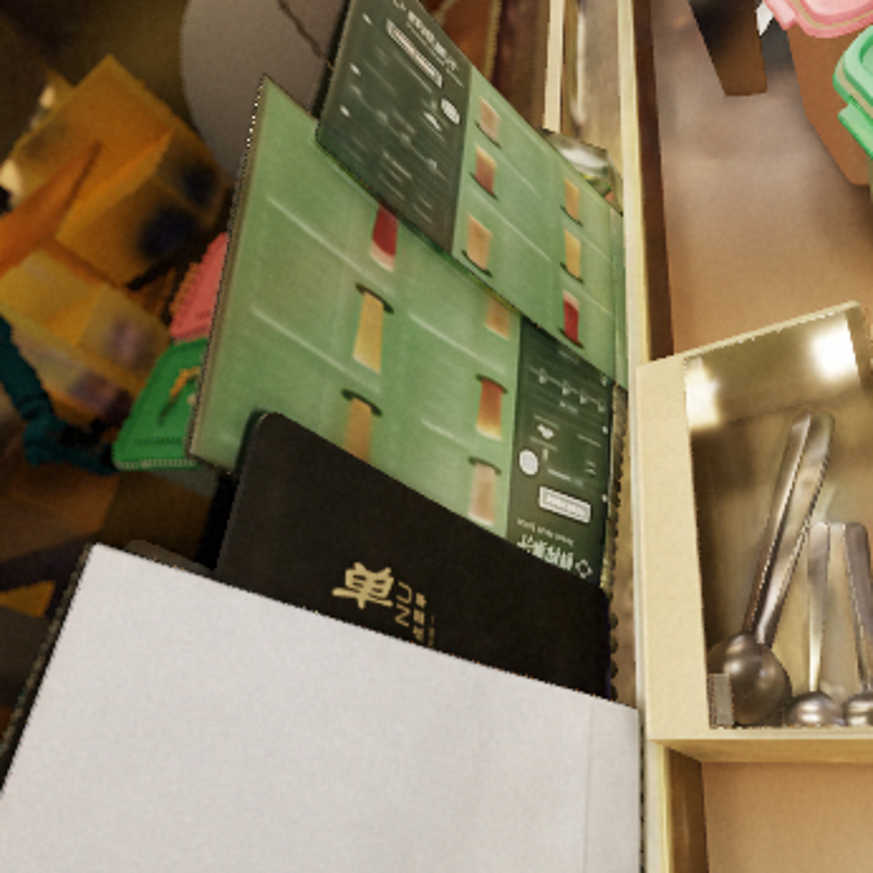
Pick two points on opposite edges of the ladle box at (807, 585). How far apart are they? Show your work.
Actual size ≈ 37.7 cm
Edge pixels: (799, 315), (813, 761)
Size in the image = √((813 - 799)² + (761 - 315)²) = 446 px
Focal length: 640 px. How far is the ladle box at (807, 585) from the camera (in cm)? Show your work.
Distance = focal length × actual size / size in the image = 640 × 37.7 / 446 = 54.1 cm
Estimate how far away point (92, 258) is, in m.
0.33
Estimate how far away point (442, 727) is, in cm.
41.2
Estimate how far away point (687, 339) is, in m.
0.81
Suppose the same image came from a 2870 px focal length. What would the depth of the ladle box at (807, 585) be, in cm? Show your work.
Distance = focal length × actual size / size in the image = 2870 × 37.7 / 446 = 242.6 cm
